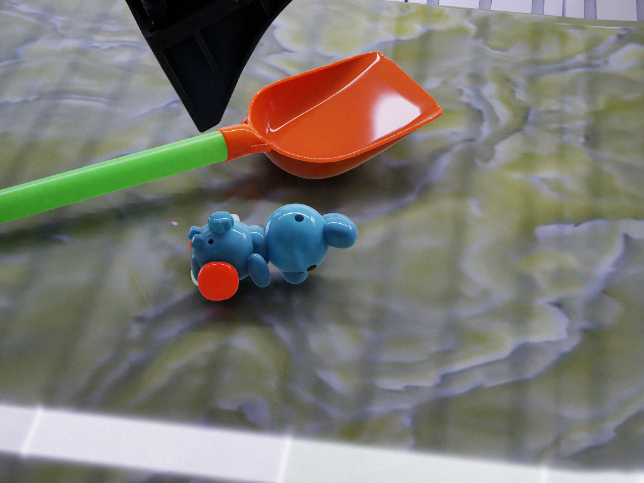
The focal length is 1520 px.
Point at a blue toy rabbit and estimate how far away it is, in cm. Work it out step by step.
Position in the image: (215, 273)
Edges: (190, 258), (355, 241)
Size in pixels = sqrt((355 - 190)^2 + (258 - 241)^2) = 166 px
Actual size ≈ 9.2 cm
Depth = focal length * actual size / size in pixels = 1520 * 9.2 / 166 = 84.2 cm
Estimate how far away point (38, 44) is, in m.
1.085
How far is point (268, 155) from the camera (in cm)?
94.8
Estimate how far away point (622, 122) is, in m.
1.023
